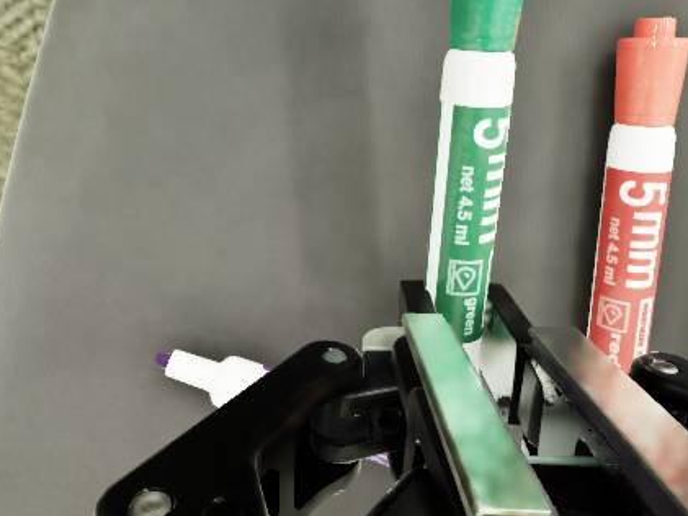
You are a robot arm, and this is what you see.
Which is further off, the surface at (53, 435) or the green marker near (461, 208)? The surface at (53, 435) lies farther out.
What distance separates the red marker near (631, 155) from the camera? Its depth is about 6.4 inches.
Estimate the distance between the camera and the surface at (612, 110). About 6.9 inches.
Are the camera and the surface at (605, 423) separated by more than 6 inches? no
